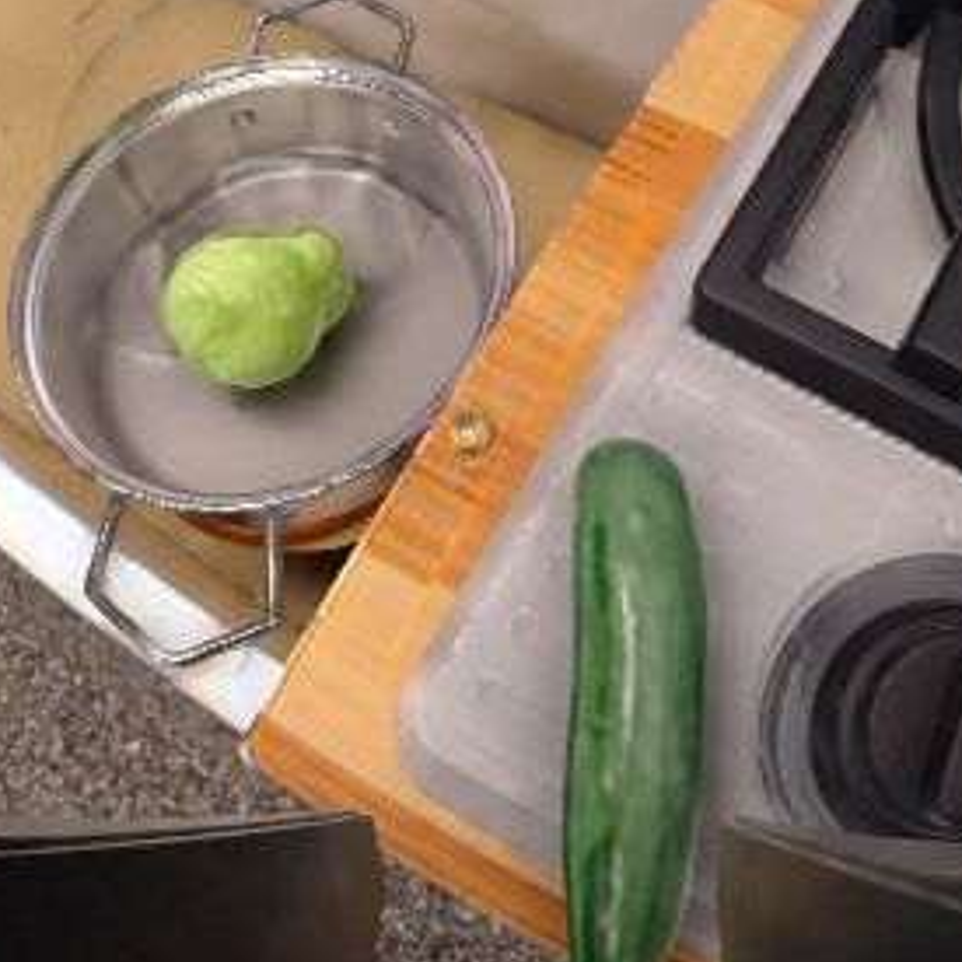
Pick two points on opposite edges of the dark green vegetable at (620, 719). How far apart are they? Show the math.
Actual span ≈ 1.6 cm
Opposite edges: (567, 718), (702, 723)
Span in the image = √((702 − 567)² + (723 − 718)²) = 135 px
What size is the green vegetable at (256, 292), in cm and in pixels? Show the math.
Actual span ≈ 2.8 cm
Opposite edges: (253, 231), (261, 384)
Span in the image = √((261 − 253)² + (384 − 231)²) = 153 px
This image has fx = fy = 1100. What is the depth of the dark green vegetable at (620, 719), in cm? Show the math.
Distance = focal length × actual span ÷ span in the image = 1100 × 1.6 ÷ 135 = 13.0 cm
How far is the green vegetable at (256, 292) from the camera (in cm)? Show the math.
Distance = focal length × actual span ÷ span in the image = 1100 × 2.8 ÷ 153 = 20.1 cm
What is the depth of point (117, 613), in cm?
16.6
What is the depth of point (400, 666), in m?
0.157
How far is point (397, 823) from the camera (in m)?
0.149
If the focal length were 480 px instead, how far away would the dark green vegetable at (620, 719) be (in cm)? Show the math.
Distance = focal length × actual span ÷ span in the image = 480 × 1.6 ÷ 135 = 5.7 cm
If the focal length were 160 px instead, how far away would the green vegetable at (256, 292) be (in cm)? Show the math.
Distance = focal length × actual span ÷ span in the image = 160 × 2.8 ÷ 153 = 2.9 cm
